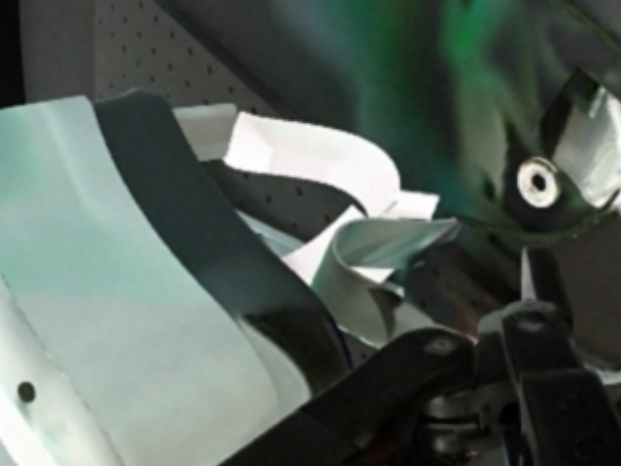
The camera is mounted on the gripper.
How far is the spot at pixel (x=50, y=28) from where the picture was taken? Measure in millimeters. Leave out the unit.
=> 702
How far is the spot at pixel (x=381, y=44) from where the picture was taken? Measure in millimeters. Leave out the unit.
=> 316
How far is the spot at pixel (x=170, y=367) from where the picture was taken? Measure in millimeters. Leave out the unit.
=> 189
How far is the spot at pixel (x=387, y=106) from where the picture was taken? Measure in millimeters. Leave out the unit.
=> 329
